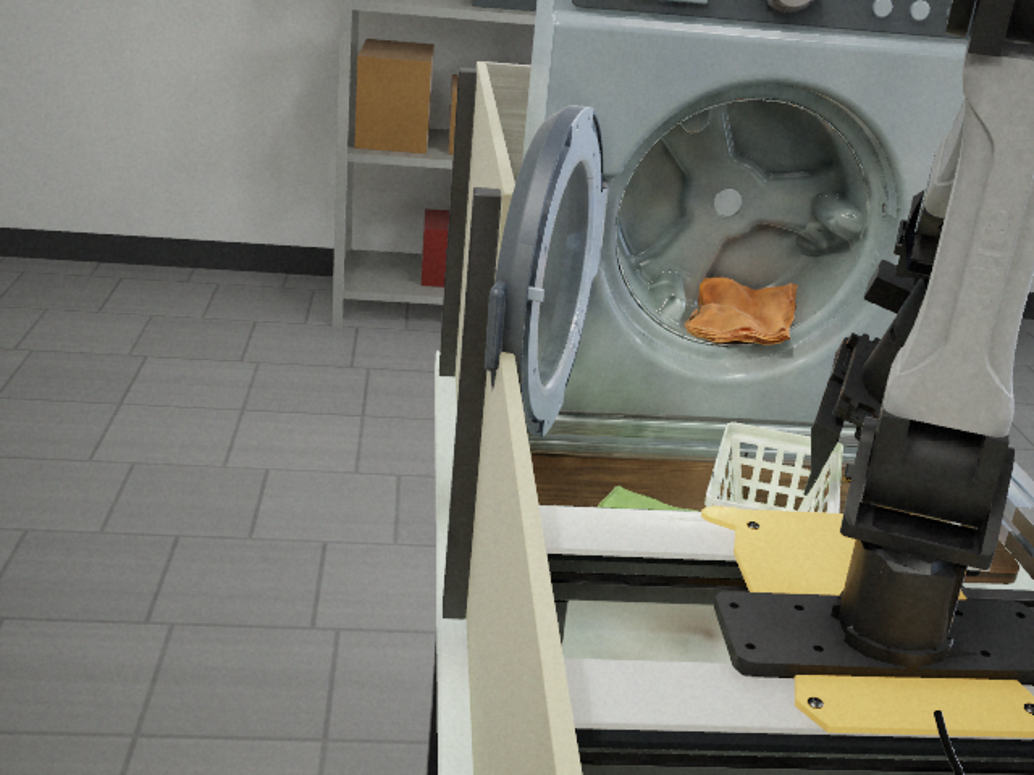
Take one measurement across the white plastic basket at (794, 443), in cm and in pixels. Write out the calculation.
Real size ≈ 10.3 cm
Edge pixels: (716, 464), (841, 473)
Size in pixels = √((841 - 716)² + (473 - 464)²) = 125 px
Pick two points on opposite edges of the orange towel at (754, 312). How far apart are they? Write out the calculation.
Real size ≈ 8.9 cm
Edge pixels: (698, 307), (793, 316)
Size in pixels = √((793 - 698)² + (316 - 307)²) = 95 px
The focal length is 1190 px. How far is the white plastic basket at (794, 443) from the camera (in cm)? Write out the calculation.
Depth = focal length · real size / size in pixels = 1190 · 10.3 / 125 = 98.1 cm
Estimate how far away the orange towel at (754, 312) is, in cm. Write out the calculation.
Depth = focal length · real size / size in pixels = 1190 · 8.9 / 95 = 111.5 cm
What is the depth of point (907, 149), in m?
1.003
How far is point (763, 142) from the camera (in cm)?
111.6
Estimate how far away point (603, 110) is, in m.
0.972
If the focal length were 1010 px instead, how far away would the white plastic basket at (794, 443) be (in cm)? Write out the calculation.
Depth = focal length · real size / size in pixels = 1010 · 10.3 / 125 = 83.2 cm
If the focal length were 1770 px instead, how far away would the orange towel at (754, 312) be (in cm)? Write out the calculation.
Depth = focal length · real size / size in pixels = 1770 · 8.9 / 95 = 165.8 cm
